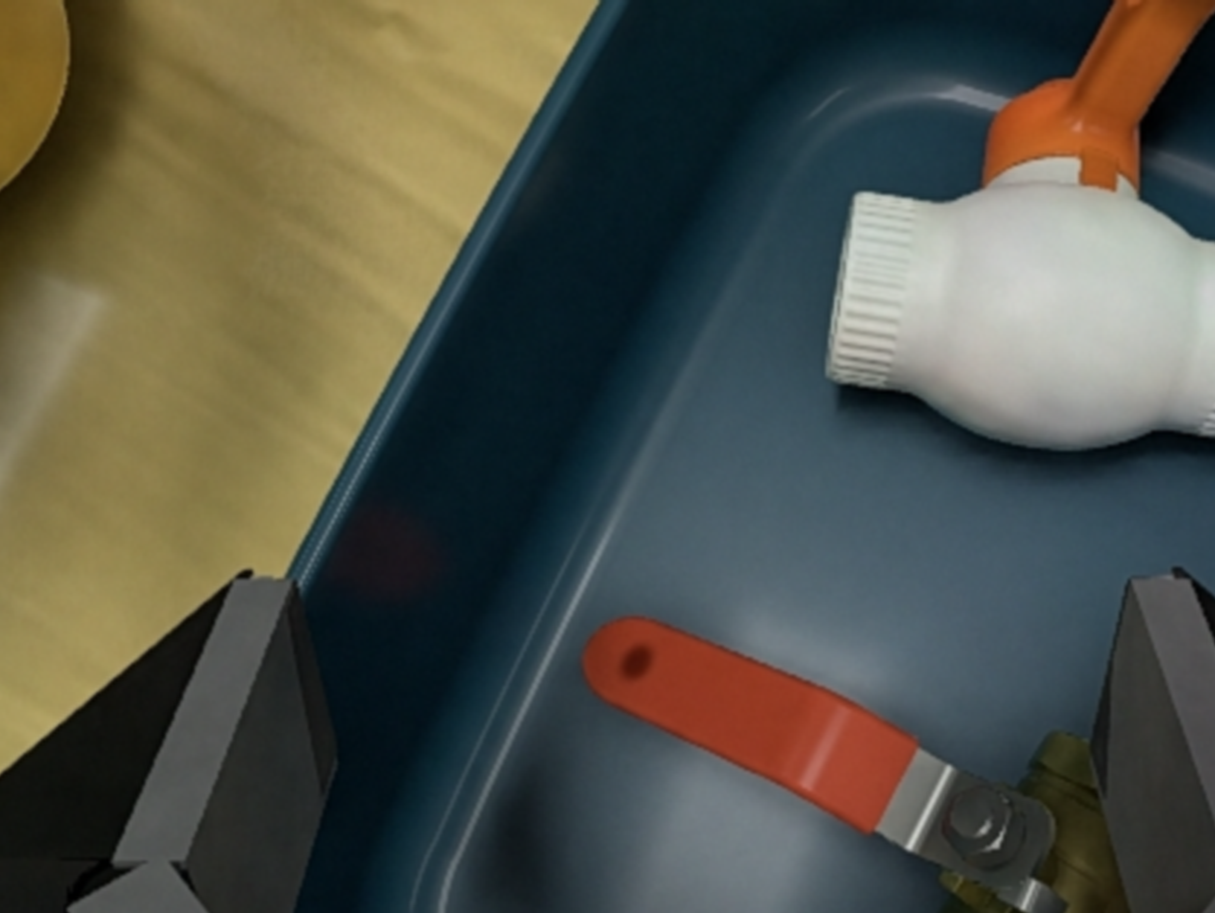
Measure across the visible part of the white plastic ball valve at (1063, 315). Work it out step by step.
Real size ≈ 6.4 cm
Endpoints: (1063, 79), (1063, 450)
Size in the image = 450 − 79 = 371 px
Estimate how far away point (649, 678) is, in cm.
23.9
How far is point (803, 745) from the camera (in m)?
0.216
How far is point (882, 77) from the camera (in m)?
0.276
